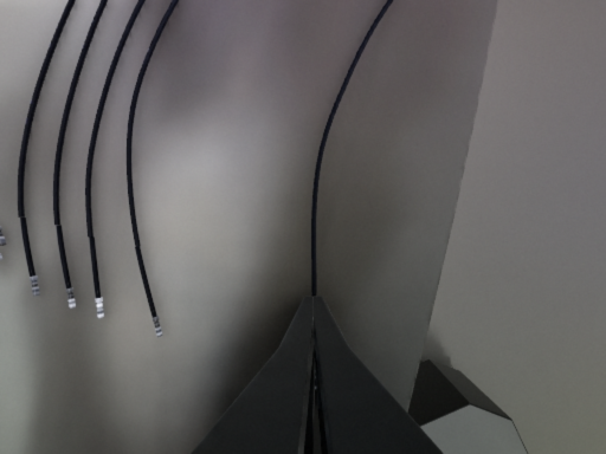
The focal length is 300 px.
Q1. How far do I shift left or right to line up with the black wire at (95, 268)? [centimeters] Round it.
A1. 8 left

